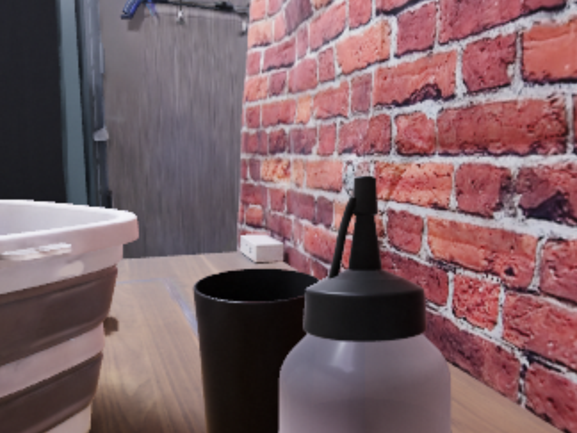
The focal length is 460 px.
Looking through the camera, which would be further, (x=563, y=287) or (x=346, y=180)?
(x=346, y=180)

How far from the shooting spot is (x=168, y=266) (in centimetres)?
109.9

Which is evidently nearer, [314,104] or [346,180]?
[346,180]

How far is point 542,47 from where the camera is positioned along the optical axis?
43.2cm

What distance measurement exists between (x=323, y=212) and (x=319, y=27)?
14.26 inches

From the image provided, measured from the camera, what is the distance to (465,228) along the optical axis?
21.67 inches

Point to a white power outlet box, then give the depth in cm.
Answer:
[269, 246], 112.5 cm

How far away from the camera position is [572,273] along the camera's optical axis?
1.349 ft

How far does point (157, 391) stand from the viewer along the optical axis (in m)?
0.527

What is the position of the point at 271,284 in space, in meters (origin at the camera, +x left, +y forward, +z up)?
(0.011, 0.382, -0.056)

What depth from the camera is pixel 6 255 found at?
0.317 m

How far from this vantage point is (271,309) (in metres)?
0.296

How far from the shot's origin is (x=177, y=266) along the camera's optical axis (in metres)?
1.099

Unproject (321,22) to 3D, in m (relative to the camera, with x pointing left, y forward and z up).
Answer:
(-0.071, 0.907, 0.373)

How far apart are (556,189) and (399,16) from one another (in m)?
0.360

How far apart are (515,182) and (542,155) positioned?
1.67 inches

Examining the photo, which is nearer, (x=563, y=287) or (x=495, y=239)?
(x=563, y=287)
